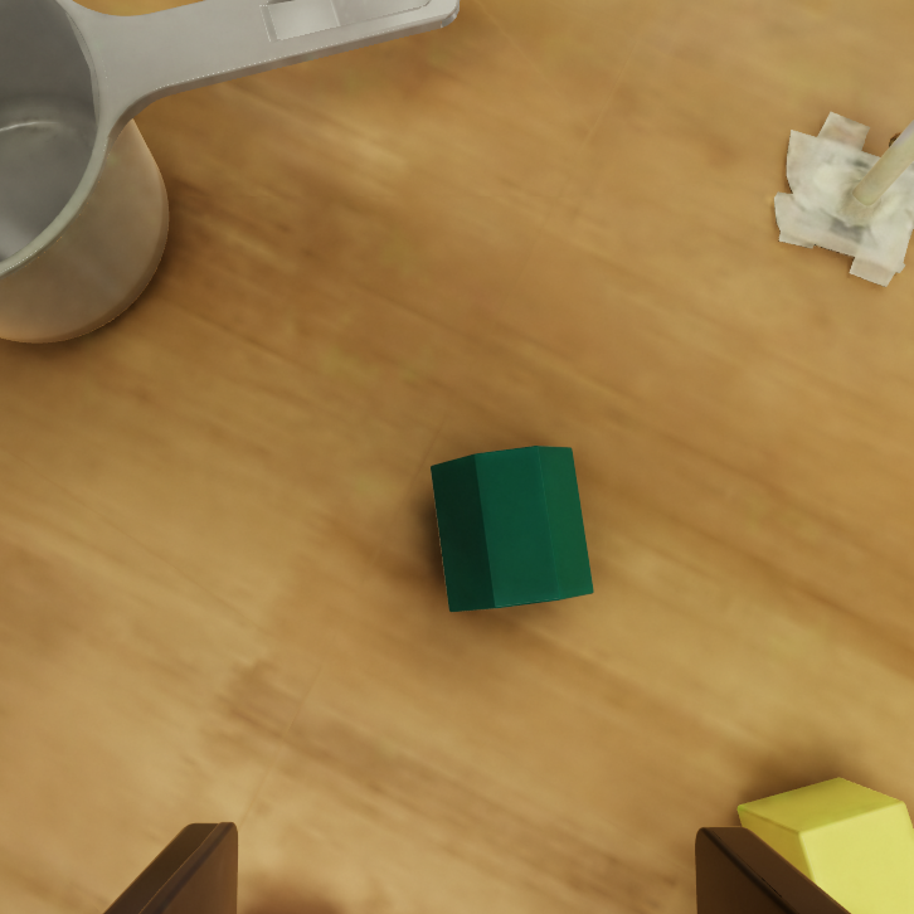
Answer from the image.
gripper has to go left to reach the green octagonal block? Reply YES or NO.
NO.
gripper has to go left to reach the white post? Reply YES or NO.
NO.
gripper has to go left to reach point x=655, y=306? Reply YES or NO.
NO.
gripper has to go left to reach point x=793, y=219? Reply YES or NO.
NO.
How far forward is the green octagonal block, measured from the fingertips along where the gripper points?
78 mm.
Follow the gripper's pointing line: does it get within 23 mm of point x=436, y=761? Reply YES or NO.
YES.
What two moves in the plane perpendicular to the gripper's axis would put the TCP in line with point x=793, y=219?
103 mm to the right, 147 mm up.
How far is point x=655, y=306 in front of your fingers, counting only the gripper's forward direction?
116 mm.
